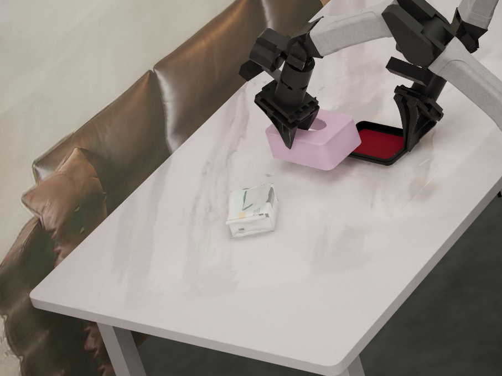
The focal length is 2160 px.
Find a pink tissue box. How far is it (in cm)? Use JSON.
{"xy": [331, 125], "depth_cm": 423.7}
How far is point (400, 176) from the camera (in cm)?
420.8
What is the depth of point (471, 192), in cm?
409.2
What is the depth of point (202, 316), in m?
3.96
